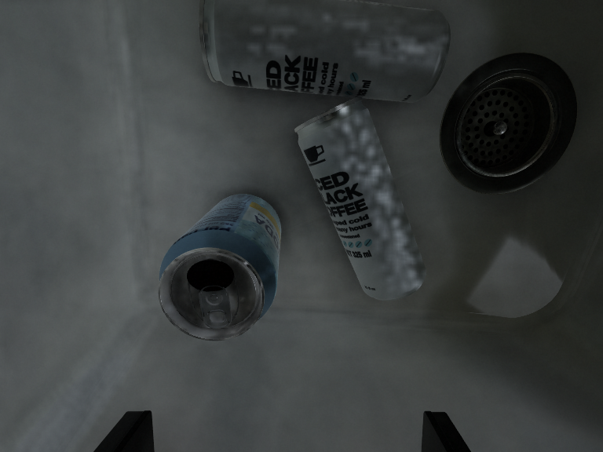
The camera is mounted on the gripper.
Question: Can you confirm the jaws are lined up with the can seen at column 378, row 241 to within 3 cm?
A: Yes B: No
Answer: B

Question: Could you tell me the side and height adjustment to line the gripper up with the sink strainer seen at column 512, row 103?
A: right by 20 cm, down by 16 cm B: left by 20 cm, up by 16 cm C: left by 20 cm, down by 16 cm D: right by 20 cm, up by 16 cm
Answer: D

Question: Is pixel column 501, row 113 right of the gripper or left of it?
A: right B: left
Answer: A

Question: From the wrist camera, does pixel column 142, row 169 show up left or right of the gripper?
A: left B: right
Answer: A

